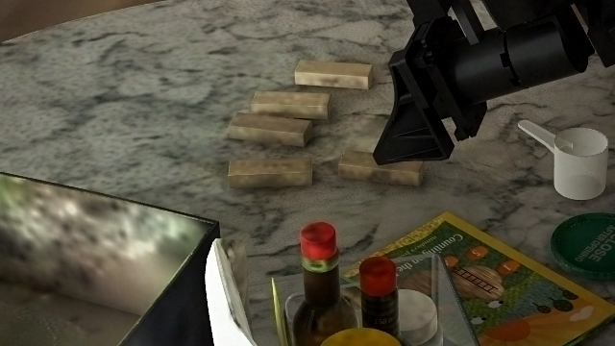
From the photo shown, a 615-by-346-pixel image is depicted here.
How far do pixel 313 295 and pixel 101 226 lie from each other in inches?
9.48

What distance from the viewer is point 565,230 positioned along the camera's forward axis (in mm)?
1332

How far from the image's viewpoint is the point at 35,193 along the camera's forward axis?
1250mm

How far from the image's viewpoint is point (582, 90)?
1.52m

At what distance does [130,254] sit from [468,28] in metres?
0.33

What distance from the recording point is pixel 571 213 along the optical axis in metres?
1.36

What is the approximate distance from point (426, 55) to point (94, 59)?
47.4 cm

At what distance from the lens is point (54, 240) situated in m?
1.27

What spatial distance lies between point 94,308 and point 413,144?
306mm

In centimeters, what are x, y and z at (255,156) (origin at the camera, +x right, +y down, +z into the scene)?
(-4.9, -1.6, 146.5)

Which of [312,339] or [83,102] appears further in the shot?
[83,102]

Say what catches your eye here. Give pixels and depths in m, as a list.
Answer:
- measuring spoon (578, 161): 1.347 m
- sauce bottle (319, 254): 1.049 m
- wooden block (245, 121): 1.487 m

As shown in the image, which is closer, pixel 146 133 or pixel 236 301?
pixel 236 301

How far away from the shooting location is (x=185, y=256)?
47.76 inches

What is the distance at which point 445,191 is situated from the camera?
1.40 metres

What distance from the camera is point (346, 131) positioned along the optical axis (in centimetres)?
149.0

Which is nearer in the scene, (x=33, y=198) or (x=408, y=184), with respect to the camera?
(x=33, y=198)

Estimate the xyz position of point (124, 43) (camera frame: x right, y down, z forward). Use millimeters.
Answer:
(-195, -137, 1658)
